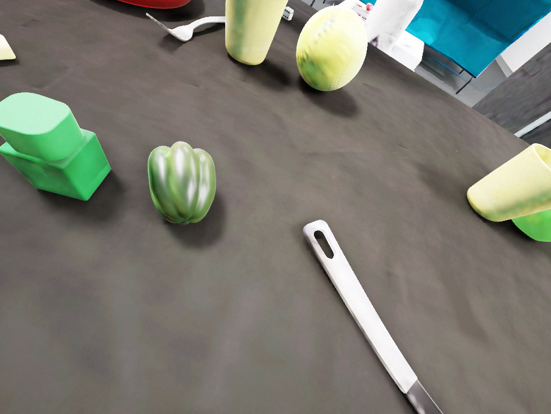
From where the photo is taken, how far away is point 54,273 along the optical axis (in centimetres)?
12.1

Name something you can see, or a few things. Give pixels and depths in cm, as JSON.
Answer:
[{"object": "spatula", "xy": [337, 270], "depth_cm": 17.5}, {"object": "yellow cup", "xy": [524, 176], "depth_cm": 24.8}, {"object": "green toy block", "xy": [70, 156], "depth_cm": 12.1}, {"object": "green vegetable", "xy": [191, 178], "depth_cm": 13.2}, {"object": "yellow ball", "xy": [324, 69], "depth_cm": 27.4}, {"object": "thin grey utensil", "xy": [183, 33], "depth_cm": 28.3}]

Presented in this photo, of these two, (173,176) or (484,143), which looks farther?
(484,143)

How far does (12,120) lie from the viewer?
10.2cm

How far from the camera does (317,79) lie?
0.288 m

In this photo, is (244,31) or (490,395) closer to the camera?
(490,395)

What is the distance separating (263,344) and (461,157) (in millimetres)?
441

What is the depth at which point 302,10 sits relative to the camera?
50.0cm

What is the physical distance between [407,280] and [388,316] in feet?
0.150

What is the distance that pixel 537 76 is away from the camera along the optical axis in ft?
3.841

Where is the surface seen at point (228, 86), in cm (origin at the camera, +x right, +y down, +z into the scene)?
(-5.8, -14.7, 26.3)

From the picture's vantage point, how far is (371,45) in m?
0.534

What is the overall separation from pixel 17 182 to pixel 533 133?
1.675 meters

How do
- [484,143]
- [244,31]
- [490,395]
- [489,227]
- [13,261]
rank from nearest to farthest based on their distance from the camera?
[13,261]
[490,395]
[244,31]
[489,227]
[484,143]

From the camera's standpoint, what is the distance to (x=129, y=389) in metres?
0.108

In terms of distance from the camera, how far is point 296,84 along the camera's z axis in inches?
12.55

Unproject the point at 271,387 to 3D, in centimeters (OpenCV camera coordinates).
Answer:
(-0.3, 10.8, 12.8)

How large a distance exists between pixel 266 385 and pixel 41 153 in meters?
0.180
